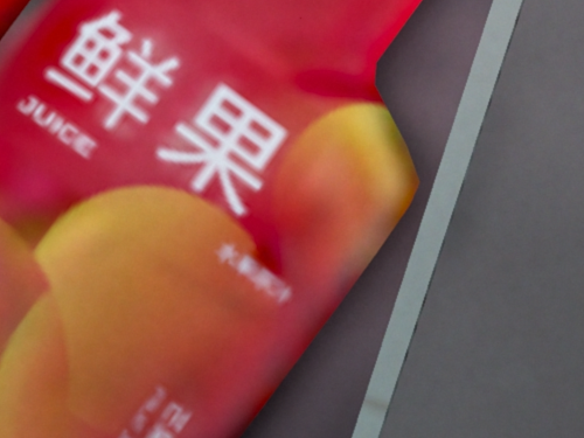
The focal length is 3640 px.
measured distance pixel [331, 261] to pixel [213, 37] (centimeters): 4.0
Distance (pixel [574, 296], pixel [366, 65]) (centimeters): 4.9
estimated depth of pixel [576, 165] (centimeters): 58.3
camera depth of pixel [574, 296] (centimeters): 58.0
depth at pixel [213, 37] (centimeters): 57.4
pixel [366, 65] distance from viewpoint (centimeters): 57.7
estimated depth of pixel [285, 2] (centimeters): 57.6
